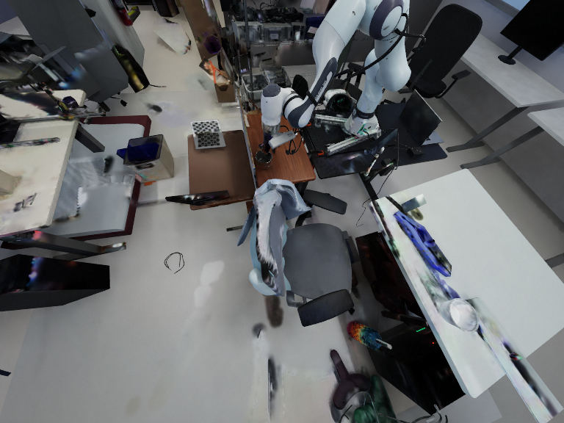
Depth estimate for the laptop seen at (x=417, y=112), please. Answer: 116.8 cm.
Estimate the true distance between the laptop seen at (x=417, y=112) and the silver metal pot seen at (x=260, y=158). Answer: 114.1 cm.
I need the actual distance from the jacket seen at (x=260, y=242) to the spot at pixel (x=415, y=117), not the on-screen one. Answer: 142.6 cm.
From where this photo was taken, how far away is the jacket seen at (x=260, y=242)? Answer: 57.1 cm.
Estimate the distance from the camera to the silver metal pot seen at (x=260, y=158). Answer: 102.4 cm.
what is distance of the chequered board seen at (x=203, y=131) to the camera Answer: 118.9 cm.
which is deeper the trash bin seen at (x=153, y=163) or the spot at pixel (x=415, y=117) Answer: The trash bin seen at (x=153, y=163).
